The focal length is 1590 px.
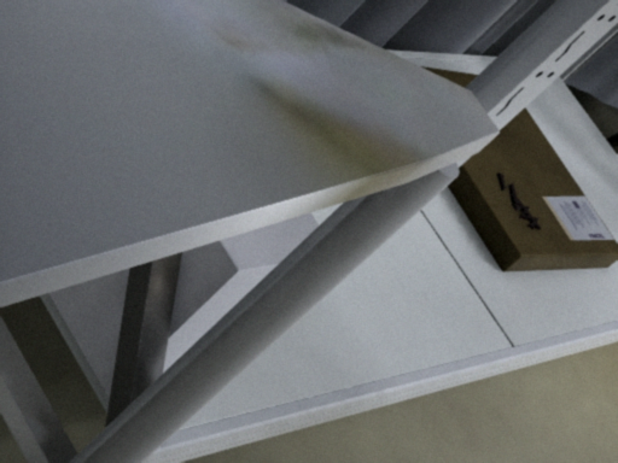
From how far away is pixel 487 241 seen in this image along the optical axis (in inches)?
81.86

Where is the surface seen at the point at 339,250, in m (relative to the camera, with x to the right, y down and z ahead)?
(0.021, 0.013, 1.097)

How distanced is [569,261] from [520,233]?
0.116 meters

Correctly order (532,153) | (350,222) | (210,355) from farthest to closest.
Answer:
(532,153), (210,355), (350,222)

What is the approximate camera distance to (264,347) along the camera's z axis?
1156 mm

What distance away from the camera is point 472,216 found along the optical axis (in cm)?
209.3

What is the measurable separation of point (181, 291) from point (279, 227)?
0.357ft

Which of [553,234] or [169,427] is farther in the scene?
[553,234]

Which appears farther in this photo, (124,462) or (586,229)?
(586,229)

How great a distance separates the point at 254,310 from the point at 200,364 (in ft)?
0.214

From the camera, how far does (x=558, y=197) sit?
88.44 inches

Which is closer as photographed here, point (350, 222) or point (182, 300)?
point (350, 222)

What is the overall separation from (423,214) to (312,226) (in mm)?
614

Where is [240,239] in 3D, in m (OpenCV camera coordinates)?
(-0.057, 0.007, 1.338)

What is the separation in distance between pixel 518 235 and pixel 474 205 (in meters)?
0.069

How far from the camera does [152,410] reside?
1205 mm

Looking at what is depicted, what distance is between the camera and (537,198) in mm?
2198

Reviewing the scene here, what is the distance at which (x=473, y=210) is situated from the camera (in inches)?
82.35

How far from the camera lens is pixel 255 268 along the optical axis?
132.7 cm

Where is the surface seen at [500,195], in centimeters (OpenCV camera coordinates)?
(25.5, -4.8, 212.1)

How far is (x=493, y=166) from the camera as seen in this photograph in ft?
7.102

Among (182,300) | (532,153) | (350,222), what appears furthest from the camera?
(532,153)

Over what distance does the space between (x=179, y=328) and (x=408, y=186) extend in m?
0.355
